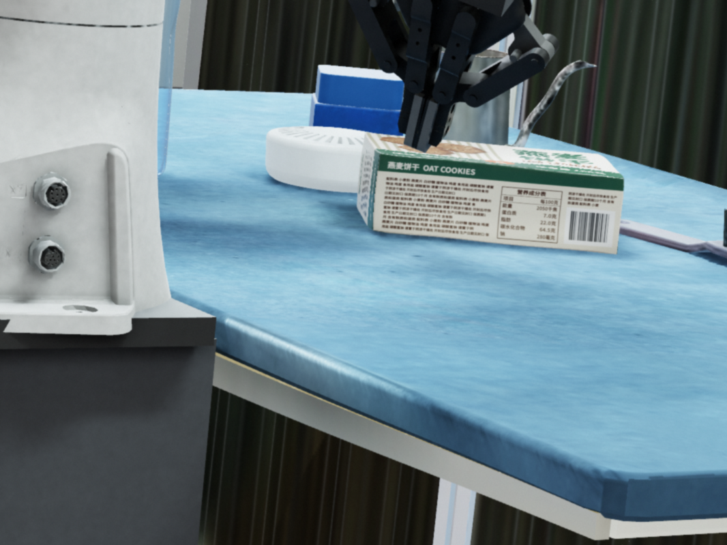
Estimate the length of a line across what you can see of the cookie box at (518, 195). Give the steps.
True size ≈ 16.1 cm
Endpoints: (358, 181), (622, 205)
Size in pixels = √((622 − 358)² + (205 − 181)²) = 265 px
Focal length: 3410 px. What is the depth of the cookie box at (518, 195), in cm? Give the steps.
Depth = focal length × true size ÷ size in pixels = 3410 × 16.1 ÷ 265 = 207.2 cm
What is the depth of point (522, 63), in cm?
190.7
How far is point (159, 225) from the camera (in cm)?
166.9
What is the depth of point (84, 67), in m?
1.608
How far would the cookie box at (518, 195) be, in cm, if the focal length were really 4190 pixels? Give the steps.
Depth = focal length × true size ÷ size in pixels = 4190 × 16.1 ÷ 265 = 254.6 cm
